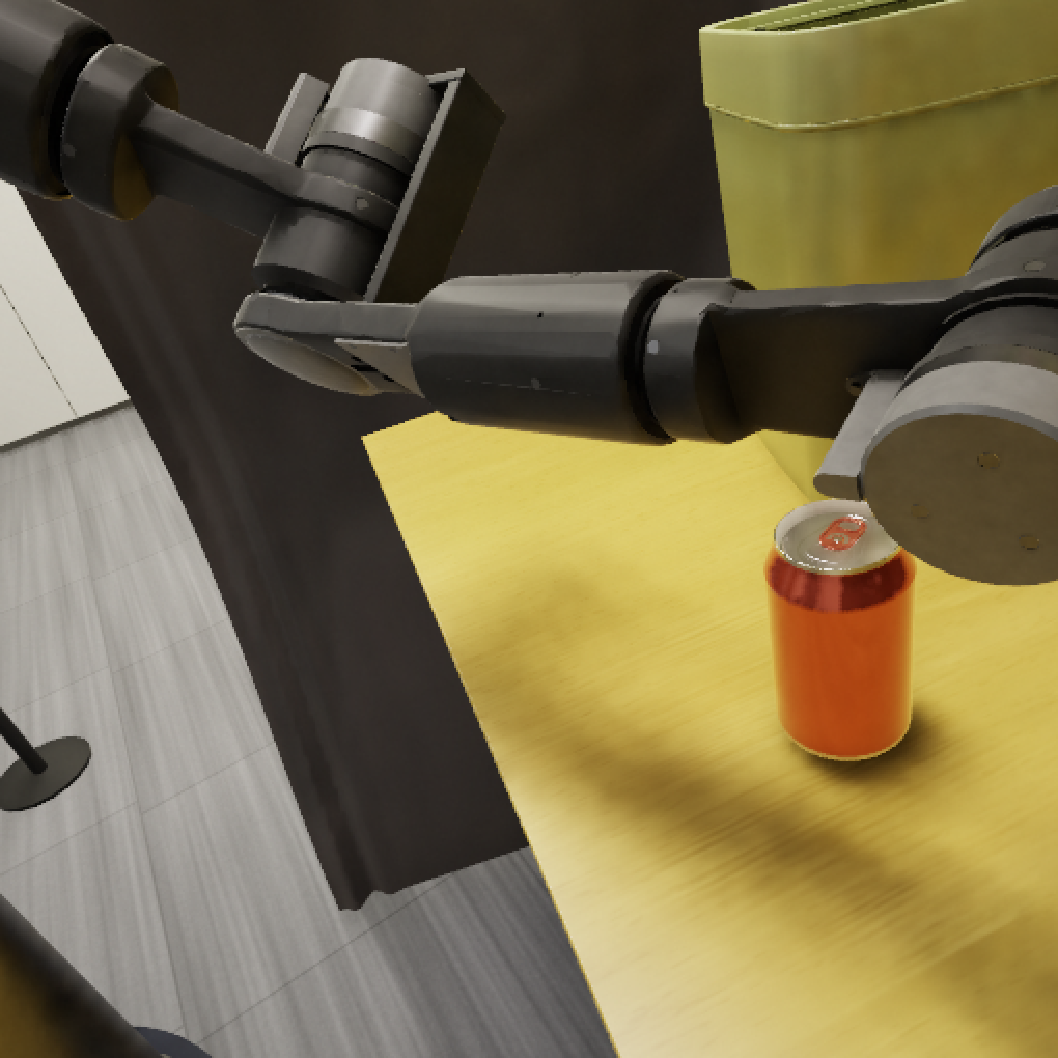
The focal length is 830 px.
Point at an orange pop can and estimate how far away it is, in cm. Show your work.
Pixel: (855, 702)
Edge pixels: (769, 629), (914, 629)
Apparent size = 914 - 769 = 145 px
Actual size ≈ 6.1 cm
Depth = focal length * actual size / apparent size = 830 * 6.1 / 145 = 34.9 cm
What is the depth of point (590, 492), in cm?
64.8
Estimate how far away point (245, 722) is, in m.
1.644
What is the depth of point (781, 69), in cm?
42.1
